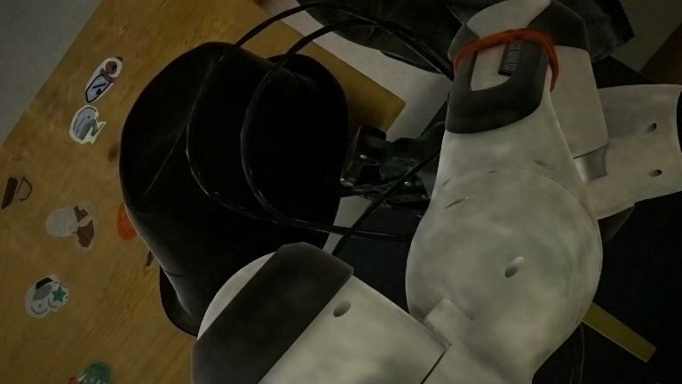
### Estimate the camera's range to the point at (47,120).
~198 cm

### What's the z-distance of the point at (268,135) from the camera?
~157 cm

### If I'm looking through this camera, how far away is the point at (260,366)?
~94 cm

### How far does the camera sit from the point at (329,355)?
~94 cm

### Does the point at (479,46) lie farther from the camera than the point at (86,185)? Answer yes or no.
no

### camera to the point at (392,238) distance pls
~138 cm

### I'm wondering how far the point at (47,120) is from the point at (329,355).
~109 cm

